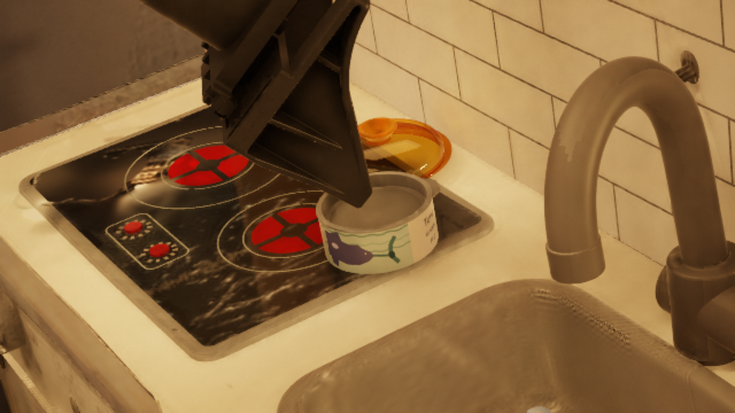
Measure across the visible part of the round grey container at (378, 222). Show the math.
True size ≈ 6.4 cm
Edge pixels: (321, 235), (433, 210)
Size in the image = √((433 - 321)² + (235 - 210)²) = 115 px
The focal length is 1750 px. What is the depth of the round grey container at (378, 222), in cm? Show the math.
Depth = focal length × true size / size in the image = 1750 × 6.4 / 115 = 97.4 cm
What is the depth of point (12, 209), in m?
1.112
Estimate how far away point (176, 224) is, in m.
1.051
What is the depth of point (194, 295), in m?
0.977
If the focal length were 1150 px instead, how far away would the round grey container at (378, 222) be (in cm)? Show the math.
Depth = focal length × true size / size in the image = 1150 × 6.4 / 115 = 64.0 cm
